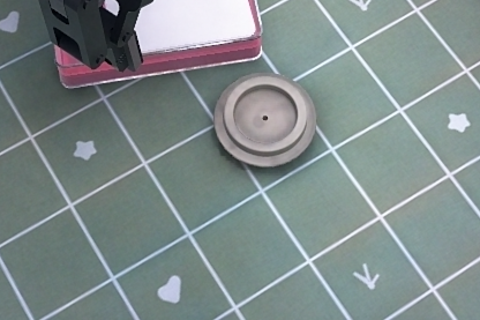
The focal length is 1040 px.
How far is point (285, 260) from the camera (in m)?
0.584
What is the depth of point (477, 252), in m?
0.587
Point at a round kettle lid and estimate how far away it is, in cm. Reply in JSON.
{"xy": [262, 105], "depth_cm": 61.3}
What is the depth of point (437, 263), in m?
0.584
